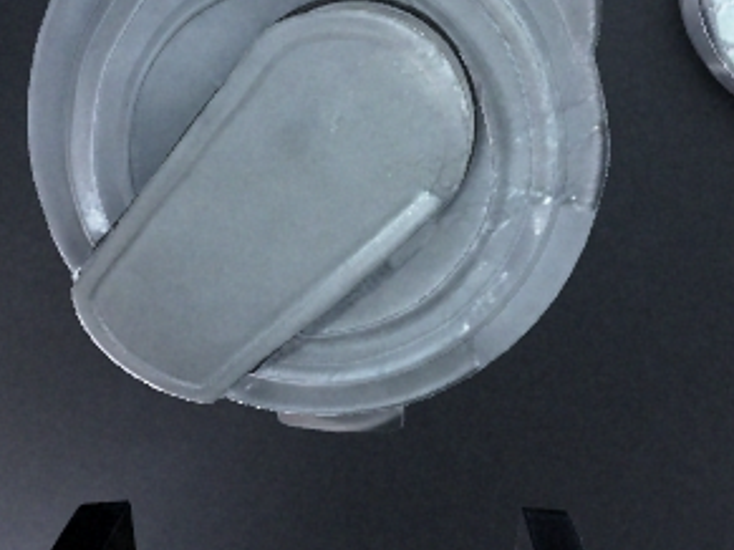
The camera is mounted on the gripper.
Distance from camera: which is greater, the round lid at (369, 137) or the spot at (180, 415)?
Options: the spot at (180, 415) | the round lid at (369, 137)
the spot at (180, 415)
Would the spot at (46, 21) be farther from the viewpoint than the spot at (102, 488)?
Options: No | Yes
No
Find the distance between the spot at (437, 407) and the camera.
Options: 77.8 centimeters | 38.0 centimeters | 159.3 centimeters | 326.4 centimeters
38.0 centimeters
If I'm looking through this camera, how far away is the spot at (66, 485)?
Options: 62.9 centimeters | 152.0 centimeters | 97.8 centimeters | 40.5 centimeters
40.5 centimeters
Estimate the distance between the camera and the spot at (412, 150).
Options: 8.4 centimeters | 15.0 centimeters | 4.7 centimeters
8.4 centimeters
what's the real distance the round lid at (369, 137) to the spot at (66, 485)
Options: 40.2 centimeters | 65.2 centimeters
40.2 centimeters
